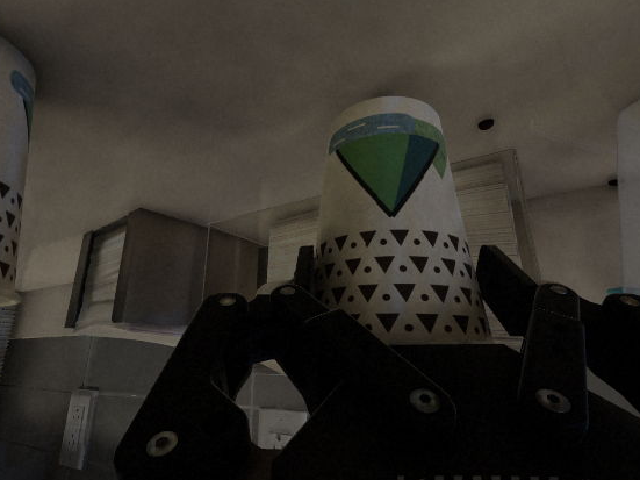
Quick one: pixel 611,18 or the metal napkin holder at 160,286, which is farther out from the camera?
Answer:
the metal napkin holder at 160,286
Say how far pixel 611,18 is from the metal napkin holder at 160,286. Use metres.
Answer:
0.38 metres
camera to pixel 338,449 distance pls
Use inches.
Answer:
3 inches
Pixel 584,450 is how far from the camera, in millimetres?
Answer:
67 millimetres
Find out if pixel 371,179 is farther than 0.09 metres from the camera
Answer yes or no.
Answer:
yes
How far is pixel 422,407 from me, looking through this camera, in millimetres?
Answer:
68 millimetres
